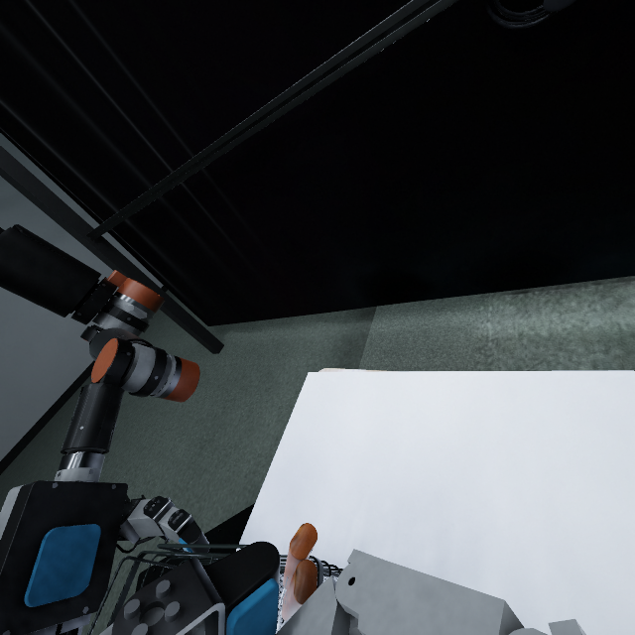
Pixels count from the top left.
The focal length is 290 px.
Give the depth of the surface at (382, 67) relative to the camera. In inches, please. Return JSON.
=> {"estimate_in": 29.2}
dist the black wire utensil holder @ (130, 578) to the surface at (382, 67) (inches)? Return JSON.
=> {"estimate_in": 41.6}
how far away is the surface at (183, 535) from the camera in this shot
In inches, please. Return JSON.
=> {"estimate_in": 12.0}
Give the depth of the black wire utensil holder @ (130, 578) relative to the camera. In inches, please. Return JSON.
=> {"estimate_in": 10.6}
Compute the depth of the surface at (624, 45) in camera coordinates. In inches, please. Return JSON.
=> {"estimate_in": 22.9}
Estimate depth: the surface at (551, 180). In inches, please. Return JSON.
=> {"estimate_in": 31.1}
